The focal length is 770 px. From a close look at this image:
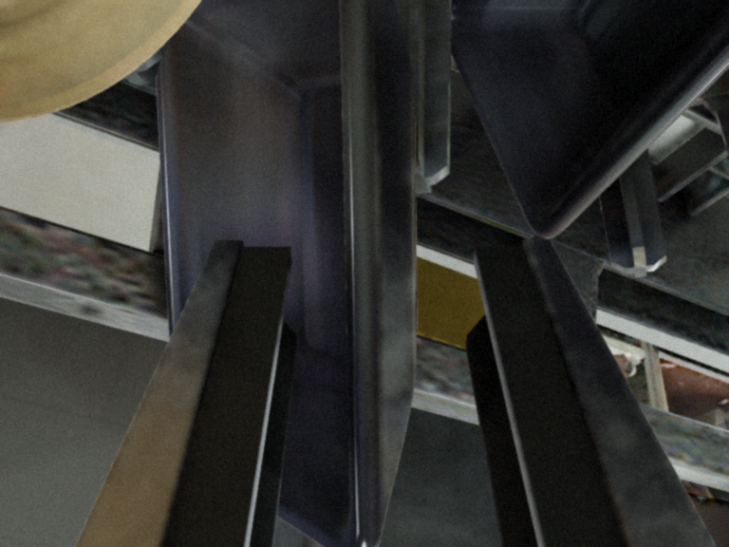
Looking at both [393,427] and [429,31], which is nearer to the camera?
[393,427]

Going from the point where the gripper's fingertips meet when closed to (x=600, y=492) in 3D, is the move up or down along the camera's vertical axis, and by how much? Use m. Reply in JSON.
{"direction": "down", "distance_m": 0.018}

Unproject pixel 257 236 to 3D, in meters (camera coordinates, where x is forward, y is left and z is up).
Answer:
(0.152, 0.021, 0.007)

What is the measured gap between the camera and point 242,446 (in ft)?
0.28

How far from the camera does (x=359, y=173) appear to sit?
10.0 cm

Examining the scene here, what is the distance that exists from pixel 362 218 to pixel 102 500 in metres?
0.05

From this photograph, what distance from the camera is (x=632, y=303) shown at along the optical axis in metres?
0.24

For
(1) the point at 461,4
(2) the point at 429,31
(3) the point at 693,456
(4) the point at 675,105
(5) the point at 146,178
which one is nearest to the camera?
(4) the point at 675,105

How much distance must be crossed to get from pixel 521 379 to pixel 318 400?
0.178ft

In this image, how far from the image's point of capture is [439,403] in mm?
184

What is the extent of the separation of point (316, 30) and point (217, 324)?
0.177 feet

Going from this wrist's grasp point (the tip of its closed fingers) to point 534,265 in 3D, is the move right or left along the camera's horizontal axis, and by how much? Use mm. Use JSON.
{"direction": "right", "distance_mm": 22}

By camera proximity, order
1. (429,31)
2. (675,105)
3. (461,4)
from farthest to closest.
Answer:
(461,4)
(429,31)
(675,105)

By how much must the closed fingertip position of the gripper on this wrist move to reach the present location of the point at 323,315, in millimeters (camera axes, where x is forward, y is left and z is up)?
(23, 11, -4)

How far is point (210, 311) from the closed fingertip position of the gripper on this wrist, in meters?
0.03

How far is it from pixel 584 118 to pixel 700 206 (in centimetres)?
11.2

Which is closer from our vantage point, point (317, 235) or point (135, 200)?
point (317, 235)

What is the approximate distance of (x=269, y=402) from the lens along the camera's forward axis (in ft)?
0.30

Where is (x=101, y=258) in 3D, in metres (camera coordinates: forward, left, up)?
(0.156, 0.053, 0.003)

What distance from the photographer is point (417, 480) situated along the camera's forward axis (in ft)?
1.48

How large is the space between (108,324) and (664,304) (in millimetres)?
176

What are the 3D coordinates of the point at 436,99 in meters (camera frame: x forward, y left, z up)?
(0.145, -0.013, 0.033)

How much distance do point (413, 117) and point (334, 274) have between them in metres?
0.03

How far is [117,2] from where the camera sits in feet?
0.28

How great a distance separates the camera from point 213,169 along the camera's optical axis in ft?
0.49

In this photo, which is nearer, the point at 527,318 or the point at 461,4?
the point at 527,318

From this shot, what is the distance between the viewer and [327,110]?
14.0 centimetres
